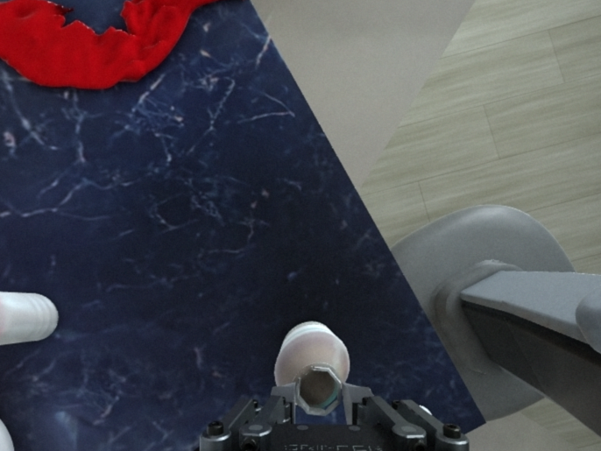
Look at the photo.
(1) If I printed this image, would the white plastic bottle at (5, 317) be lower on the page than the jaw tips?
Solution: No.
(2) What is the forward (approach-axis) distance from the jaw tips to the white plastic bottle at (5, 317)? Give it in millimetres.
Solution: Approximately 125mm.
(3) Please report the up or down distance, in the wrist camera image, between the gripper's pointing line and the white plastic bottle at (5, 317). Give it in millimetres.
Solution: Should be 35mm up.
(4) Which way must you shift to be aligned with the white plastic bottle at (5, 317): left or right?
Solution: My answer: left.
